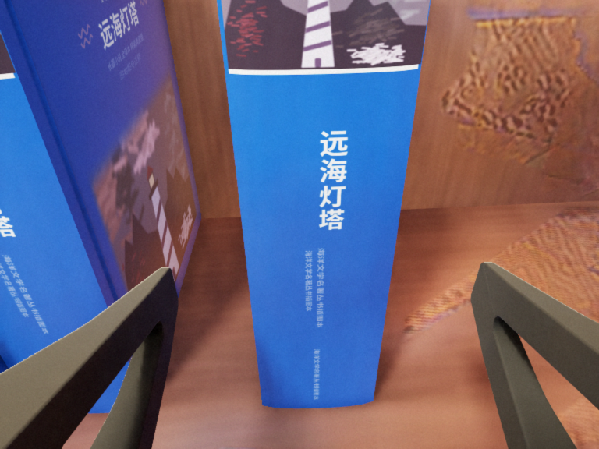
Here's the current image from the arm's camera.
**Question:** how far is the surface at x=527, y=435 from the surface at x=239, y=90 in real life
**Answer:** Roughly 10.5 cm in a straight line.

**Question:** What is the depth value of the blue book at x=304, y=81?
**Answer:** Looks like 11.2 cm.

**Question:** Does the surface at x=225, y=292 or the surface at x=527, y=435 sit farther from the camera?
**Answer:** My answer is the surface at x=225, y=292.

